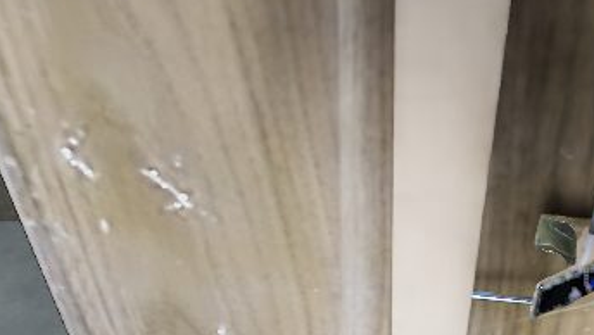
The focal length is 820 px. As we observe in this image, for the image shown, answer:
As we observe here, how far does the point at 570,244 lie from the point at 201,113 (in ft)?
0.400

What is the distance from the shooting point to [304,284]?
299 millimetres

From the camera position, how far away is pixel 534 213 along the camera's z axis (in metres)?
0.262

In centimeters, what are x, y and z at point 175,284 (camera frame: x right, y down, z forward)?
(-4.4, 4.2, 30.6)

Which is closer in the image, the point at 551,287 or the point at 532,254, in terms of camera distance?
the point at 551,287

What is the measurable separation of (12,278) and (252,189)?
143.5cm

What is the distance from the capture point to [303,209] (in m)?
0.270

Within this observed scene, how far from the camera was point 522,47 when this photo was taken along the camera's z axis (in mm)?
215

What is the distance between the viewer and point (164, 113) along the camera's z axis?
0.803 ft

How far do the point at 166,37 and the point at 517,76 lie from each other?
97mm

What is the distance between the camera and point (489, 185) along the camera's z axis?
0.835 feet

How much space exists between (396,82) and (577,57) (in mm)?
52

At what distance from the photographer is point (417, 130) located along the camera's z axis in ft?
0.722

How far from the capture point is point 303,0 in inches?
8.33

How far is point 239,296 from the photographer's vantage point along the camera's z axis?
0.308 metres

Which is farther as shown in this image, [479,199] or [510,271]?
[510,271]

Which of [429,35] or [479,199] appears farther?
[479,199]

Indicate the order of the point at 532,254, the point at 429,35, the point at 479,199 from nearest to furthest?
the point at 429,35
the point at 479,199
the point at 532,254

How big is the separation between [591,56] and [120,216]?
16.0 centimetres

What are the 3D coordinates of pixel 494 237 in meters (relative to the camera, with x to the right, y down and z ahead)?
(0.066, 0.024, 0.272)

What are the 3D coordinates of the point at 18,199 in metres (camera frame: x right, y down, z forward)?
(-0.091, 0.010, 0.279)

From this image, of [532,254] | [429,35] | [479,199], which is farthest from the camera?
[532,254]
